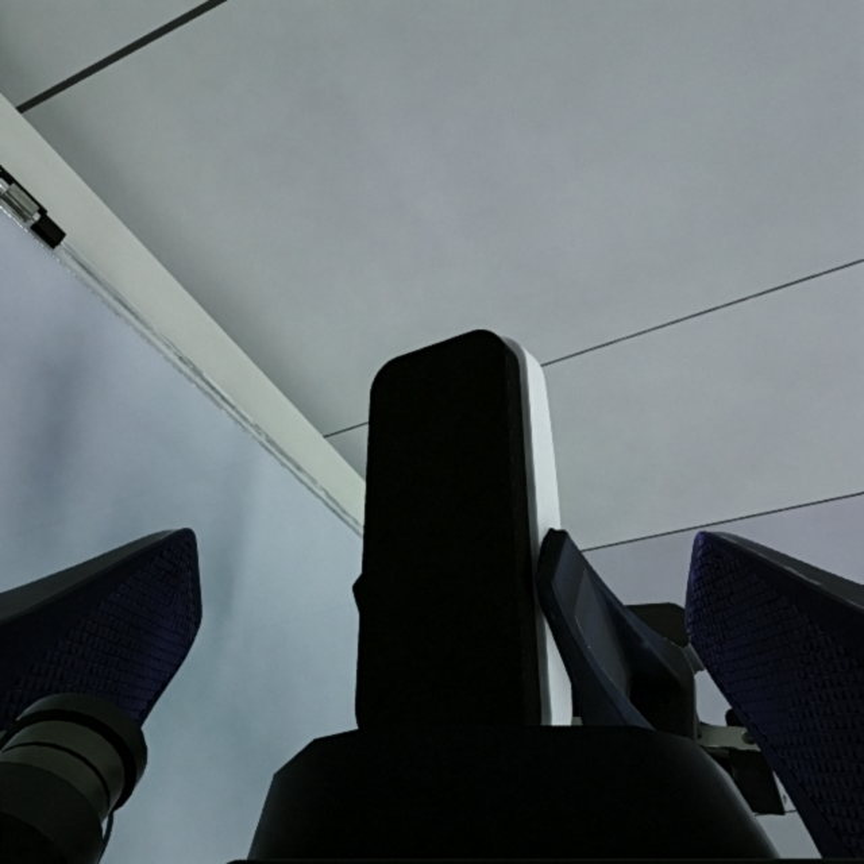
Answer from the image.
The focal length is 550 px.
### Along the gripper's pointing direction, would the point at (416, 467) lie beyond a 2 in advance?
[a] No [b] Yes
b

### Along the gripper's pointing direction, would the point at (461, 459) lie beyond a 5.3 in advance?
[a] Yes [b] No
b

### Along the gripper's pointing direction, would the point at (197, 308) lie beyond a 6 in advance?
[a] No [b] Yes
b

